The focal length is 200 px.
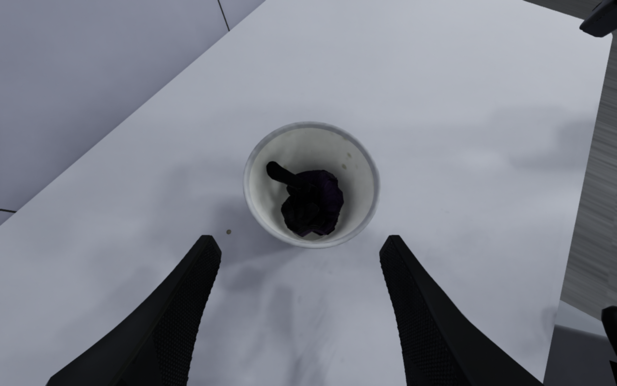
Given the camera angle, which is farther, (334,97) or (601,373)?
(601,373)

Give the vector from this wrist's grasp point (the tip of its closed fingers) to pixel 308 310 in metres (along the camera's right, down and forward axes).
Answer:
(0.004, 0.092, 0.084)

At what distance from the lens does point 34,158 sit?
0.760ft

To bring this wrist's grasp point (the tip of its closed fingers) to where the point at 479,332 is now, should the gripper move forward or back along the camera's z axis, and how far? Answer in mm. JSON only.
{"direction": "back", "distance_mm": 48}

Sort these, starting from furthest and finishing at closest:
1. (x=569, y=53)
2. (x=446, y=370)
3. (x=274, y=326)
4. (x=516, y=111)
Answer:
(x=569, y=53) → (x=516, y=111) → (x=274, y=326) → (x=446, y=370)

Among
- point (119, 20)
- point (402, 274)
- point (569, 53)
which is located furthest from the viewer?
point (569, 53)

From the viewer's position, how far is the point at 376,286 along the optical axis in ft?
0.689

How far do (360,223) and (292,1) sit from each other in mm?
467

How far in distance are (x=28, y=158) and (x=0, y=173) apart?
26 mm

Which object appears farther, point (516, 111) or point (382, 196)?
point (516, 111)

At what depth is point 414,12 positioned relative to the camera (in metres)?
0.364

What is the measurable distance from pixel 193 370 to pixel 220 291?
2.72 inches

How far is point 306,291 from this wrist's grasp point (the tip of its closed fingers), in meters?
0.117

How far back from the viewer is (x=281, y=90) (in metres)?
0.302

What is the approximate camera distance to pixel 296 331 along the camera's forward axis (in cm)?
19.7

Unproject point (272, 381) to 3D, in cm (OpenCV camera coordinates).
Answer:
(-3.3, 17.5, 18.3)

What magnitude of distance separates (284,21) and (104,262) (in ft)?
1.473

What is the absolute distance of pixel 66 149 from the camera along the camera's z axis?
0.251 meters

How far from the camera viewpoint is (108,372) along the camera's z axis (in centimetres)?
6.1

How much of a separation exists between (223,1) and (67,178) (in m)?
0.344

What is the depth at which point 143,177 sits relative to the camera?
0.254 meters

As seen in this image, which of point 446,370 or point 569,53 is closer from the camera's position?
point 446,370

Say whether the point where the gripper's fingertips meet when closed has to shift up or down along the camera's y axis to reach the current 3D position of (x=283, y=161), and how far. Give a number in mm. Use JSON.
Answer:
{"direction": "up", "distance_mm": 55}

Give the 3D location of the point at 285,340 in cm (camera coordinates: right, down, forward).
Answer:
(-2.3, 14.5, 19.4)

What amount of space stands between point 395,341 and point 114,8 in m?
0.469

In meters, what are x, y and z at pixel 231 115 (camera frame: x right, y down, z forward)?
(-0.112, -0.113, 0.287)

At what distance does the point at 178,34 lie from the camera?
0.289 meters
